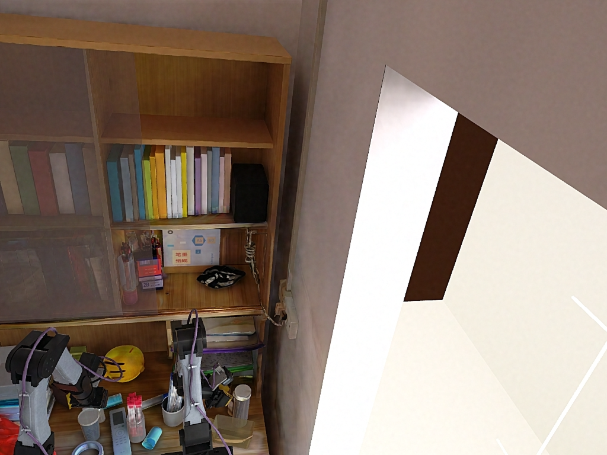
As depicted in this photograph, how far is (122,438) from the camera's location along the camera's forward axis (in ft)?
5.12

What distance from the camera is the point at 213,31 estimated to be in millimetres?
1346

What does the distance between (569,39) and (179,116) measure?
121.9 centimetres

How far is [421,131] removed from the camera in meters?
0.85

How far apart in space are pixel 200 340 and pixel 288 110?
2.546 ft

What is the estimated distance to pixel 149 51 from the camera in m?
1.08

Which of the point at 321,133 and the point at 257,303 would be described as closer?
the point at 321,133

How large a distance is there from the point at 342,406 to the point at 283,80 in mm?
871

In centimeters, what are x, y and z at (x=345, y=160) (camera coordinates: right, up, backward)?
(8.9, 14.1, -97.4)

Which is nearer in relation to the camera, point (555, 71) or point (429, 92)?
point (555, 71)

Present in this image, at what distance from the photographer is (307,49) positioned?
1.29 m

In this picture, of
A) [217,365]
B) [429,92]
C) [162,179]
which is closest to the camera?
[429,92]

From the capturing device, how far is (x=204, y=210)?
4.788ft

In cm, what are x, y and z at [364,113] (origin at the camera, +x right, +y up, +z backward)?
(11.5, 21.3, -86.0)

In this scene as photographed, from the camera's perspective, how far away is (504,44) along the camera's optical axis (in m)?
0.47

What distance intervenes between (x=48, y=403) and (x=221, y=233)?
0.86 meters

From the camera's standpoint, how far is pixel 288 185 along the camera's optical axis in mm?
1560
